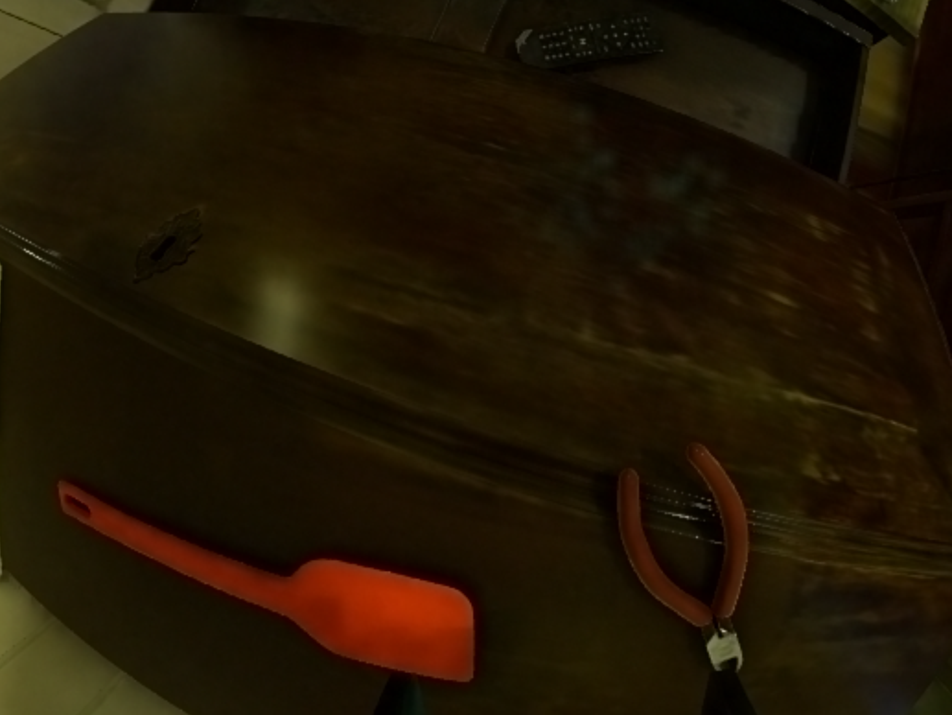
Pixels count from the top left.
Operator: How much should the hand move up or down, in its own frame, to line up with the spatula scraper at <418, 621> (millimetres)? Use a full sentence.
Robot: The up/down offset of the spatula scraper at <418, 621> from the tool axis, in the gripper frame, is 27mm down.
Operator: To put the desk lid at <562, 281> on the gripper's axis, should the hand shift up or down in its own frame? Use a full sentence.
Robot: For pointing at the desk lid at <562, 281>, the required vertical shift in the gripper's own frame is up.
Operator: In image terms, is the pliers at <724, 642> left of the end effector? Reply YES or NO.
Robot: NO
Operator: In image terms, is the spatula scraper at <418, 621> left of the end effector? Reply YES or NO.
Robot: YES
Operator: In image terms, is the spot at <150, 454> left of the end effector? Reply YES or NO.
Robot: YES
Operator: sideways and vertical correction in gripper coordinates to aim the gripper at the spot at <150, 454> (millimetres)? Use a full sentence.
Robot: Aligning the claw with the spot at <150, 454> in the tool frame takes 200mm left and 35mm up.
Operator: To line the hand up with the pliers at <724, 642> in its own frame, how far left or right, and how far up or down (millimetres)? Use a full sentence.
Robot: To line the gripper up with the pliers at <724, 642> in its own frame, it should move 73mm right and 41mm down.
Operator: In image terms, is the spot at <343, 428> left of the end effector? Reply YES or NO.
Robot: YES
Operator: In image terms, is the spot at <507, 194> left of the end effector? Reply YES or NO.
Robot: YES
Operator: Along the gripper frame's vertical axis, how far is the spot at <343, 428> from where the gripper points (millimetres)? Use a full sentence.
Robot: For the arm to point straight at the spot at <343, 428>, its up/down shift in the gripper frame is 58mm up.
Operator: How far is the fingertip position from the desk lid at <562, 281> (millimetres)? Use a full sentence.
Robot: From the fingertips, the distance to the desk lid at <562, 281> comes to 177mm.
